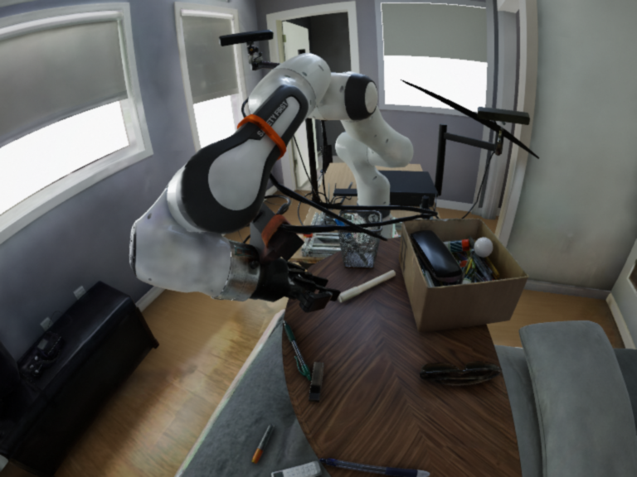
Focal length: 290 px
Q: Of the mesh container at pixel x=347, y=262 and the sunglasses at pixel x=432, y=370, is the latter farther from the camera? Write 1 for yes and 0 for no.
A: 0
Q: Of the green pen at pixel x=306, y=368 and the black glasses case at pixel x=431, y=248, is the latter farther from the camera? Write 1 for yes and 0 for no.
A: 1
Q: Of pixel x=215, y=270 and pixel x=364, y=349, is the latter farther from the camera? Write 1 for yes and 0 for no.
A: 1
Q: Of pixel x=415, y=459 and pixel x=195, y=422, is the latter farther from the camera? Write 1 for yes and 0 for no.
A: 1
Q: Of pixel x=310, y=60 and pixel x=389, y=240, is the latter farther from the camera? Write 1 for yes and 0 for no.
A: 1
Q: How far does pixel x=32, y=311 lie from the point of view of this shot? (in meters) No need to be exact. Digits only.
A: 1.07
